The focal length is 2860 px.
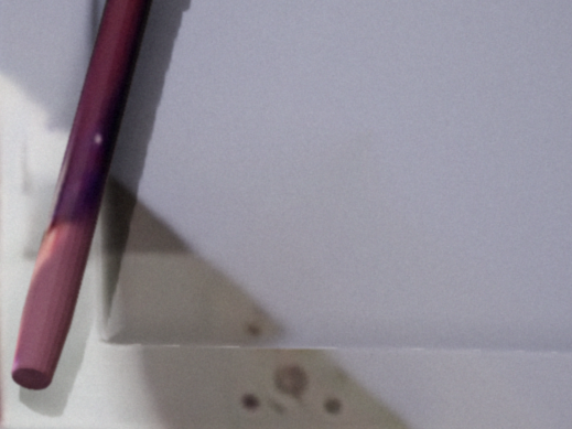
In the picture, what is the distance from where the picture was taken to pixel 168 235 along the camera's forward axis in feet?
2.000

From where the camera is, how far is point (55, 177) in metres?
0.607

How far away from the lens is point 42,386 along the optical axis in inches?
22.56

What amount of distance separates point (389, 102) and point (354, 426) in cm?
9.0

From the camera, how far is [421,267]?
0.616m

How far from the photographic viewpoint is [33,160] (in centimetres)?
60.9

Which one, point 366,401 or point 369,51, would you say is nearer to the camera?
point 366,401

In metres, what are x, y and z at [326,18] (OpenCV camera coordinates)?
(0.009, -0.045, 0.652)

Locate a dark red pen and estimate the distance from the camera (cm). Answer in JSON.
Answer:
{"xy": [84, 156], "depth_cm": 59.9}

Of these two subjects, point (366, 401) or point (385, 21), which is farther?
point (385, 21)

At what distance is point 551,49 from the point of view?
2.162 feet

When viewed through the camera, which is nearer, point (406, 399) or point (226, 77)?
point (406, 399)

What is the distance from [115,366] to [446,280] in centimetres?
7.8

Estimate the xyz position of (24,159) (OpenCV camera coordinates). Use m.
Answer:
(-0.056, -0.012, 0.609)

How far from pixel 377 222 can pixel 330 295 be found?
0.023 m

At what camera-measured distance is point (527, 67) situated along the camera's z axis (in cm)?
65.4

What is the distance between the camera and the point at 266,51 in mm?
643

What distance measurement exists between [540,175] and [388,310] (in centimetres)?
5.3
